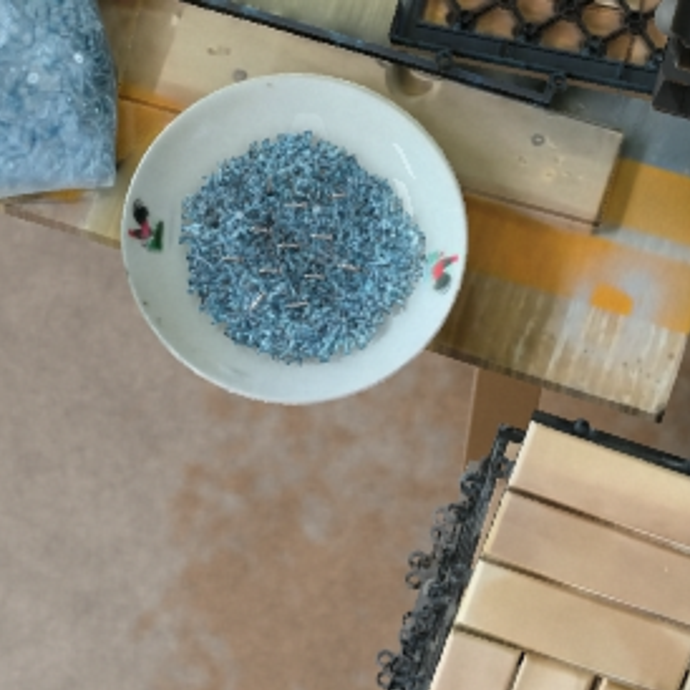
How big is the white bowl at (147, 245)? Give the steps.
Actual size ~ 22.4 cm
Edge pixels: (141, 161), (447, 314)
Apparent size = sqrt((447 - 141)**2 + (314 - 161)**2) = 342 px
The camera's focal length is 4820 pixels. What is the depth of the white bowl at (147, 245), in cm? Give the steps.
Distance from the camera = focal length * actual size / apparent size = 4820 * 22.4 / 342 = 315.7 cm
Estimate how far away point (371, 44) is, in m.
3.189
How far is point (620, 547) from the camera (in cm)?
304.6
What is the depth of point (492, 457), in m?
3.100
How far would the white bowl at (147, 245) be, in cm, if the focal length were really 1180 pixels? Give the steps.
Distance from the camera = focal length * actual size / apparent size = 1180 * 22.4 / 342 = 77.3 cm
